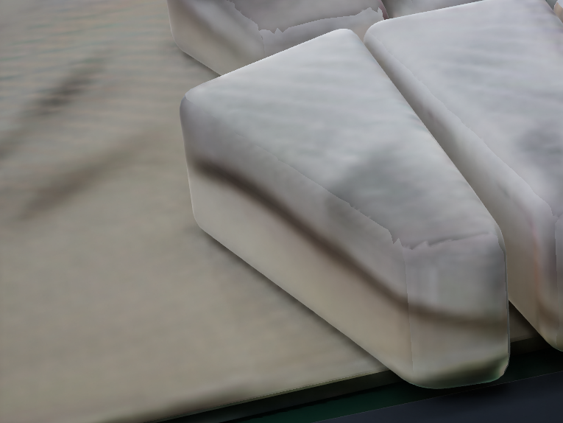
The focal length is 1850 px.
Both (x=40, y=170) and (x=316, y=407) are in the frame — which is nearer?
(x=316, y=407)

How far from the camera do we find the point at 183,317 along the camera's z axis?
0.482m

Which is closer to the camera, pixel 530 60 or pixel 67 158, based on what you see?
pixel 530 60

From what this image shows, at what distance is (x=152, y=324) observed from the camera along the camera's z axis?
0.480 meters

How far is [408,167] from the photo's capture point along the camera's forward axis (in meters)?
0.449

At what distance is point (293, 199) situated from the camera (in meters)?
0.459

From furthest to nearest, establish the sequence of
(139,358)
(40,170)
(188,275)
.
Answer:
(40,170), (188,275), (139,358)

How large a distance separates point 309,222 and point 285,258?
0.070ft

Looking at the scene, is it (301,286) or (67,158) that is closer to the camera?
(301,286)

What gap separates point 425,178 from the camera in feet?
1.453

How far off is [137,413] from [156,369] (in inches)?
0.73

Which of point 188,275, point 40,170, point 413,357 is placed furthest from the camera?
point 40,170

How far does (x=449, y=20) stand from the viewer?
0.518m

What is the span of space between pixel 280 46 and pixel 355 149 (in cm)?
11.6

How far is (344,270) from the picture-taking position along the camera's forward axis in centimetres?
44.8

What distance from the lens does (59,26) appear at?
65.7 cm

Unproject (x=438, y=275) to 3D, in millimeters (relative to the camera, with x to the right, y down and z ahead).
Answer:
(36, 15, 422)

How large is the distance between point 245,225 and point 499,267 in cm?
8.8

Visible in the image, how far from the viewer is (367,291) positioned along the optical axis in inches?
17.38

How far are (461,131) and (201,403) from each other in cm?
9.5

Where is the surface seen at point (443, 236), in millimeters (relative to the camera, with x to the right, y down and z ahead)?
(37, 6, 421)

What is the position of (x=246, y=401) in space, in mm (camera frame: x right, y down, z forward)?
(-9, 46, 447)

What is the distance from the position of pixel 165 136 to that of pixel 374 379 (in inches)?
5.84
